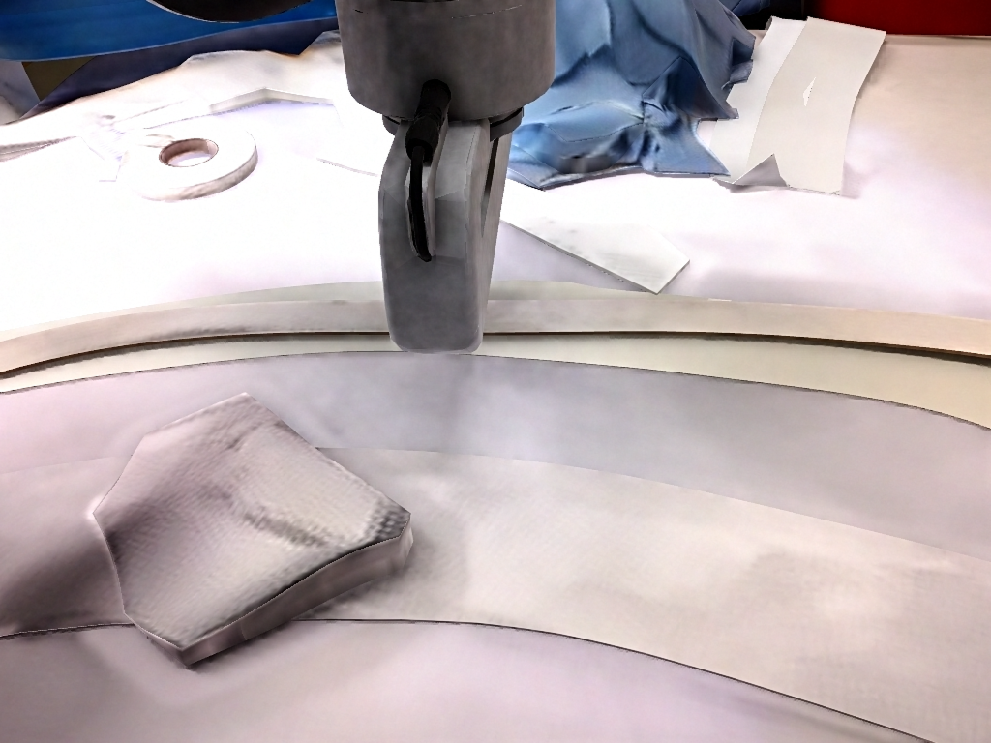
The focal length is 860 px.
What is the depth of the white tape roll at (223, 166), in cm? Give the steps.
Real size: about 9.0 cm
Opposite edges: (123, 174), (256, 147)
Size in the image = sqrt((256 - 123)^2 + (174 - 147)^2) = 136 px
Depth = focal length * real size / size in the image = 860 * 9.0 / 136 = 56.9 cm
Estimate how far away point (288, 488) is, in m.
0.36
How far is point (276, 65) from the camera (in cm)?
70.5
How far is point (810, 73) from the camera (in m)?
0.66
